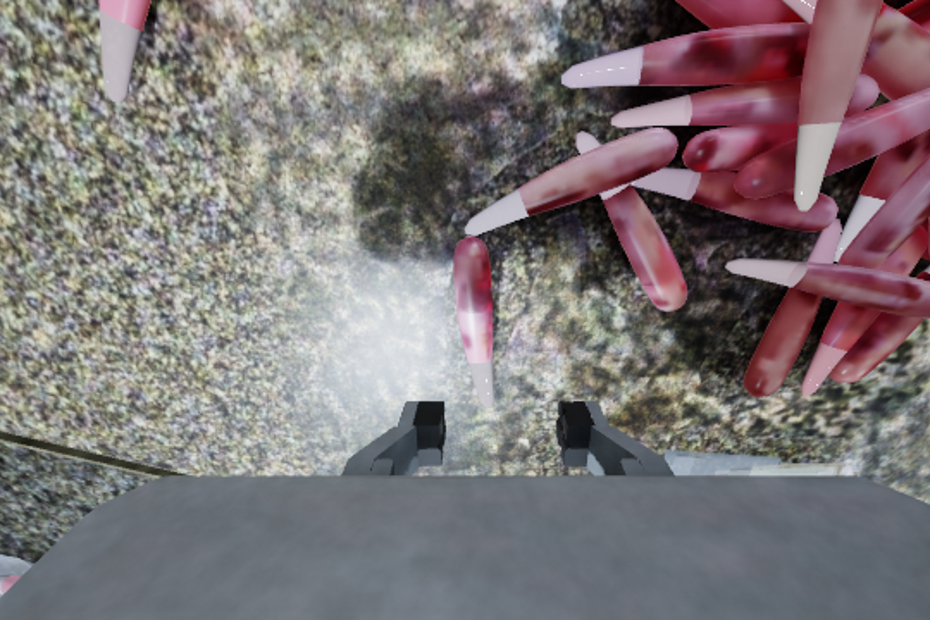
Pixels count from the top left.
the point at (159, 298) offset from fingertips along pointing direction - 0.07 meters.
the point at (159, 298) lateral offset from jaws - Left 0.18 meters.
